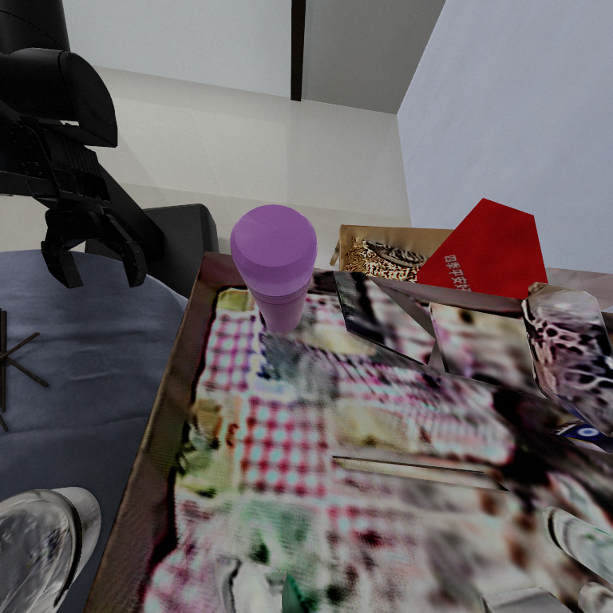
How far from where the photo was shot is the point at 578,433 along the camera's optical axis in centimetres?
28.9

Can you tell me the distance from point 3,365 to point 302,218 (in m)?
0.792

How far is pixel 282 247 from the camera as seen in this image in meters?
0.123

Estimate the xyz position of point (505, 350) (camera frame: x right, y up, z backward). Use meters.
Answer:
(0.360, -0.080, -0.339)

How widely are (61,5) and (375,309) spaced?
0.683 meters

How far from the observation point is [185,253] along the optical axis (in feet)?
3.036

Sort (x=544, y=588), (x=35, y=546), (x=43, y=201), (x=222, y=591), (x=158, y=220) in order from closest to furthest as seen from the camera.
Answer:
(x=222, y=591), (x=544, y=588), (x=35, y=546), (x=43, y=201), (x=158, y=220)

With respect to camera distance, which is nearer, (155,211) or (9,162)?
(9,162)

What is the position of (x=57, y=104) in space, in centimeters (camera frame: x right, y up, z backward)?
(-37.4, 30.5, -28.2)

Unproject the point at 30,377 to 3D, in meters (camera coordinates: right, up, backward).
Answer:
(-0.635, -0.163, -0.432)

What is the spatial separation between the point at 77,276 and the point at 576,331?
0.878 metres

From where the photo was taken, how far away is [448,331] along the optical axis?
1.118ft

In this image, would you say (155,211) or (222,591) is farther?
(155,211)

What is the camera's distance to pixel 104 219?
1.176 feet

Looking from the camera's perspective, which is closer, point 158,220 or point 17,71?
point 17,71

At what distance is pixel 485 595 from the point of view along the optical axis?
24.2 cm

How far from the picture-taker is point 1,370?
43.5 centimetres

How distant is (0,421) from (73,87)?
2.187ft

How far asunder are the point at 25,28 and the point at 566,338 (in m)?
0.886

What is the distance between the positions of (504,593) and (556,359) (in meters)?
0.320

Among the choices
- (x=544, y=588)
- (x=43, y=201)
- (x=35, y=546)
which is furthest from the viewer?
(x=43, y=201)

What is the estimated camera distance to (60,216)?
0.319 m

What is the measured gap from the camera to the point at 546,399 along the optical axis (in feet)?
1.062
